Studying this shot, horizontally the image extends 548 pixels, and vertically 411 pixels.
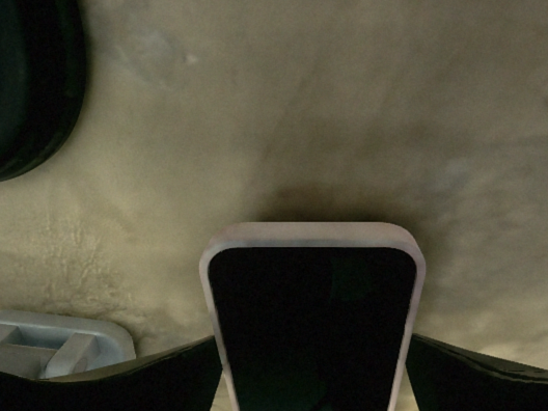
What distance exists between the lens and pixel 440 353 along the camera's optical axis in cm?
8.0

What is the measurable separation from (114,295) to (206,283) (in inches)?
2.72

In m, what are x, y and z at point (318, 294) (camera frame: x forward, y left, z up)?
(0.101, -0.016, -0.031)

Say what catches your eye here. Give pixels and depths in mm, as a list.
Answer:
- phone [288, 351]: 117 mm

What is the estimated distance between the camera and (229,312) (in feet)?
0.361

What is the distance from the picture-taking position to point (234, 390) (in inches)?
5.19

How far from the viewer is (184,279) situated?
139 millimetres

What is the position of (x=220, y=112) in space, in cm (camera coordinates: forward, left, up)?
(10.4, 1.7, 3.1)

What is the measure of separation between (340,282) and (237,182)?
0.052 meters

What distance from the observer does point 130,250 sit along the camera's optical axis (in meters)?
0.136

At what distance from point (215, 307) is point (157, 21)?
93mm

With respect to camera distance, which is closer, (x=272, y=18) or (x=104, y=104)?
(x=272, y=18)

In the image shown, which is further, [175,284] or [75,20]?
[175,284]

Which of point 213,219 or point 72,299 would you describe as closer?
point 213,219

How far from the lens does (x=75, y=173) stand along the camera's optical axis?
0.124 meters

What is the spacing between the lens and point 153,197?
123mm

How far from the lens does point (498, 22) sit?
0.256 ft

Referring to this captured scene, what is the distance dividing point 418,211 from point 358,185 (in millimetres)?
26
